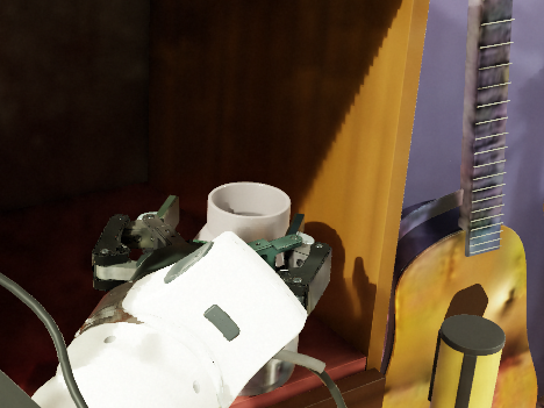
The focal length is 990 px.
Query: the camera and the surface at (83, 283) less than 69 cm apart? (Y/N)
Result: N
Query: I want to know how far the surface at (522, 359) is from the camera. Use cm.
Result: 144.1
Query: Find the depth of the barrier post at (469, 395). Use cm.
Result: 103.5
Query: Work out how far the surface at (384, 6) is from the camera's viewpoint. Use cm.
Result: 69.8
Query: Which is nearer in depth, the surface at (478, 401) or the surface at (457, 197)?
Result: surface at (478, 401)
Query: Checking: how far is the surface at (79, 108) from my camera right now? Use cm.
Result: 99.0
